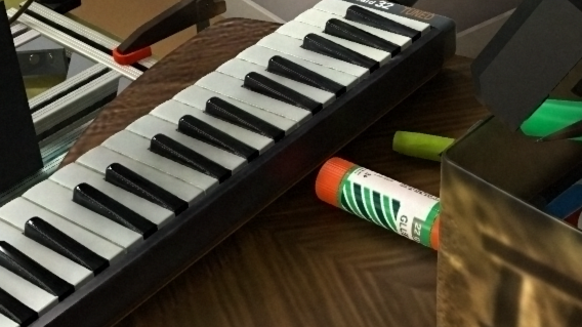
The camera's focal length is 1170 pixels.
**Question:** For my lab report, what is the width of the glue stick near <358, 197>, in centimetres? Format: JSON
**Answer:** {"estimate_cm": 2.5}

**Question:** How far away from the viewer does the glue stick near <358, 197> sit, in centimetres? Format: JSON
**Answer:** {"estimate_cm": 63.3}

